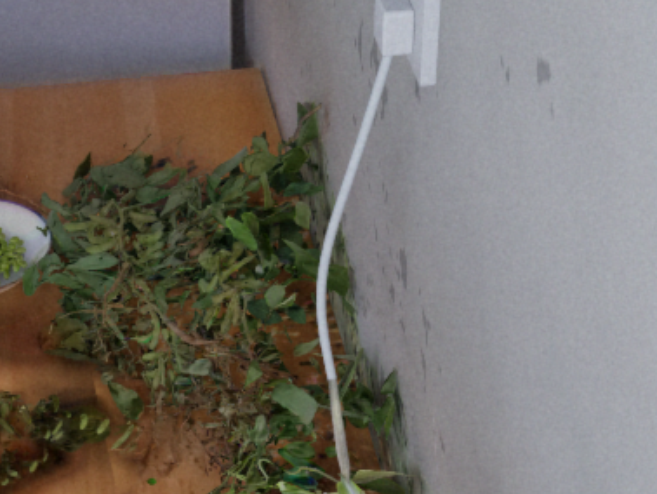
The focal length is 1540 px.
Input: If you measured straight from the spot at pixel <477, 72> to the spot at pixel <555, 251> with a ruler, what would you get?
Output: About 0.20 meters
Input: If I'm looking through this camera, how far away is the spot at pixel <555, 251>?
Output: About 0.98 meters
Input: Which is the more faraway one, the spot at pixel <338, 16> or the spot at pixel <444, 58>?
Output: The spot at pixel <338, 16>
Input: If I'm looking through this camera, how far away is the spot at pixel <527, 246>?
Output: About 1.04 meters
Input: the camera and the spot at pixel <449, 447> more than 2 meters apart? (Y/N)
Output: N
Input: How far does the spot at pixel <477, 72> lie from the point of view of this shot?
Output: About 1.12 meters
